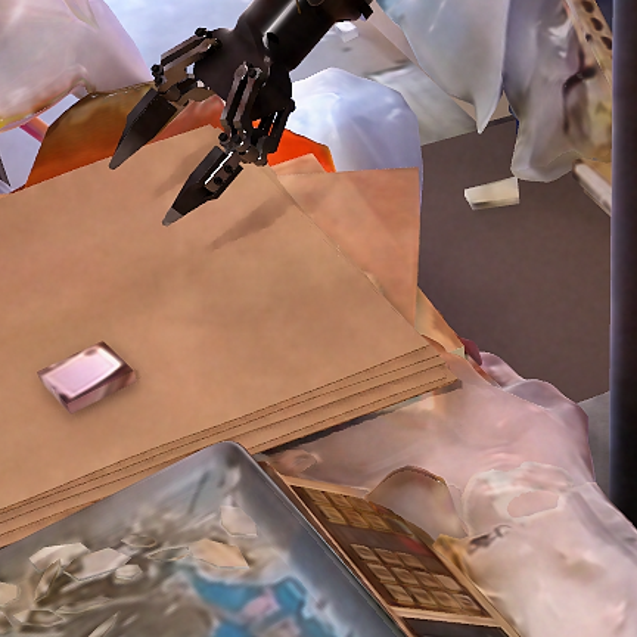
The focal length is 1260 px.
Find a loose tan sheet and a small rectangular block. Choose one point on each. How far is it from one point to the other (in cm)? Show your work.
Loose tan sheet: pixel (363, 218), depth: about 94.2 cm
Small rectangular block: pixel (80, 378), depth: about 77.8 cm
Gap in the image plane: about 19.2 cm
Depth gap = 94.2 - 77.8 = 16.4 cm
Straight-line distance = sqrt(gap in the image plane^2 + depth gap^2) = sqrt(19.2^2 + 16.4^2) = 25.3 cm
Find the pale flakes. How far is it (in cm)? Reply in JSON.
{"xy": [83, 564], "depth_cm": 60.8}
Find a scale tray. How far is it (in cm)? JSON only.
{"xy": [279, 599], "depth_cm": 58.3}
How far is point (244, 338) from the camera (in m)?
0.819
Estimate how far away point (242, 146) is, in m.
0.782
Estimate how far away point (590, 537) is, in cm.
75.3
